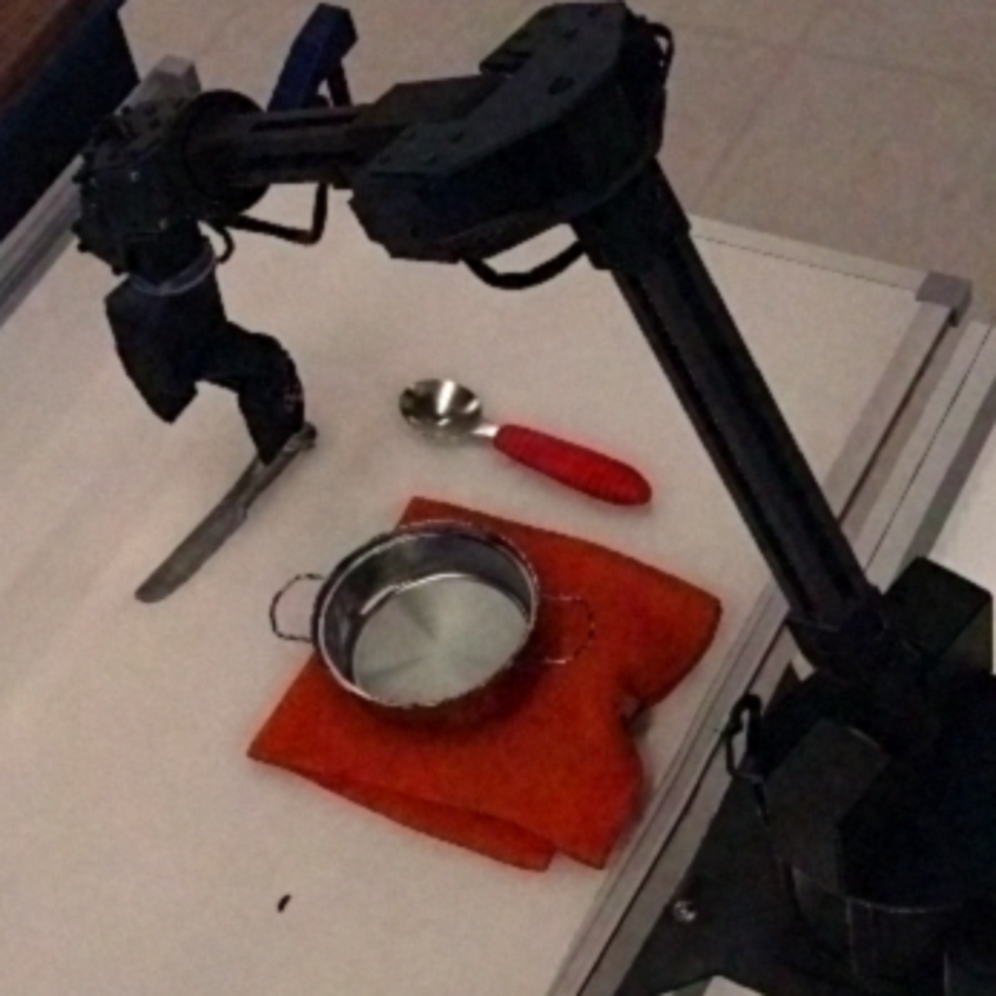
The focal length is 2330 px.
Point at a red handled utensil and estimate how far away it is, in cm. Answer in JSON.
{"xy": [426, 400], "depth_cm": 113.2}
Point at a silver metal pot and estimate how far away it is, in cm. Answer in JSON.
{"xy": [446, 661], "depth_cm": 101.4}
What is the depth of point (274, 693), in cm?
104.1
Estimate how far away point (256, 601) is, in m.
1.08
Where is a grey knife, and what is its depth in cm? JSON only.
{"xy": [228, 520], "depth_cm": 111.3}
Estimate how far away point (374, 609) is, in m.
1.05
